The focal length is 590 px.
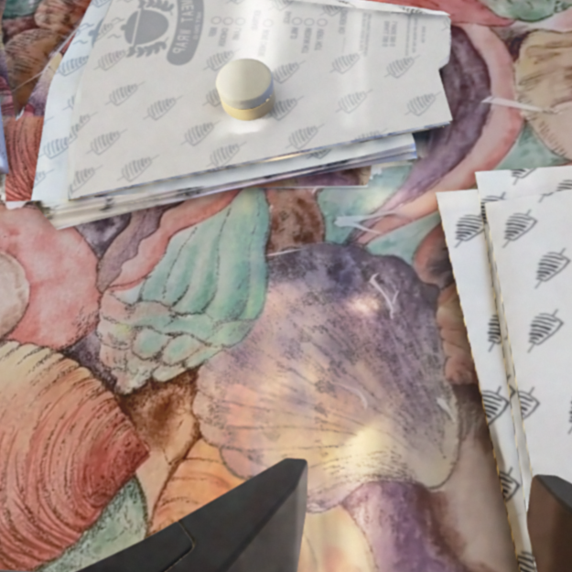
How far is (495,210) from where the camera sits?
1.210 ft

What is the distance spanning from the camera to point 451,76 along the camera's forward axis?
0.446 metres

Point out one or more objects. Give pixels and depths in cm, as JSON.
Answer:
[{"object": "white printed paper", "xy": [550, 258], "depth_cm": 34.1}]

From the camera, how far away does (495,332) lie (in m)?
0.334

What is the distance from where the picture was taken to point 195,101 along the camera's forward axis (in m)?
0.445

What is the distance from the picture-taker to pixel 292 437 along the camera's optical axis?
1.120ft

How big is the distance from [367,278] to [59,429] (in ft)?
0.690

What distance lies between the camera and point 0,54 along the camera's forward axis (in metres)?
0.517

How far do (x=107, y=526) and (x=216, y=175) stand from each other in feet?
0.770

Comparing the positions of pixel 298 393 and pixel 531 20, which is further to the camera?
pixel 531 20

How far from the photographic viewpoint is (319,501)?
32.3 cm

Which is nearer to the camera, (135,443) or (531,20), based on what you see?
(135,443)

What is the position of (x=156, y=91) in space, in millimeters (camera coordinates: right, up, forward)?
(-93, 141, 454)

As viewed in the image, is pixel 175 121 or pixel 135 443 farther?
pixel 175 121

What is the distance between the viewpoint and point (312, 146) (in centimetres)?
41.4

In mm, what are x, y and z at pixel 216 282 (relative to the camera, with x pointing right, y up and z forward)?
(-45, 2, 394)

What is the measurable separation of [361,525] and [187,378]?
0.451 ft

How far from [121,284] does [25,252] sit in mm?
75
